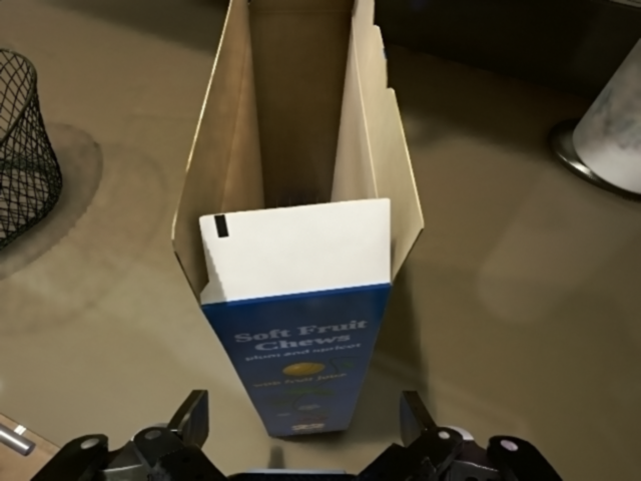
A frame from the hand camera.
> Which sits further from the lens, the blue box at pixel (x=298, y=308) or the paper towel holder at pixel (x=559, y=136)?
paper towel holder
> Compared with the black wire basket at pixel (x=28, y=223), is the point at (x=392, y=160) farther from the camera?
no
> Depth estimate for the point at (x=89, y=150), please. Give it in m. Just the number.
0.448
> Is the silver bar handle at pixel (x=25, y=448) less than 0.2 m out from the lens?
no
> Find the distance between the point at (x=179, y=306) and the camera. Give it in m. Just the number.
0.349
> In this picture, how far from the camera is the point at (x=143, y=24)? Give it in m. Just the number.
0.599
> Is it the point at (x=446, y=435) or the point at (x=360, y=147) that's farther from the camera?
point at (x=360, y=147)
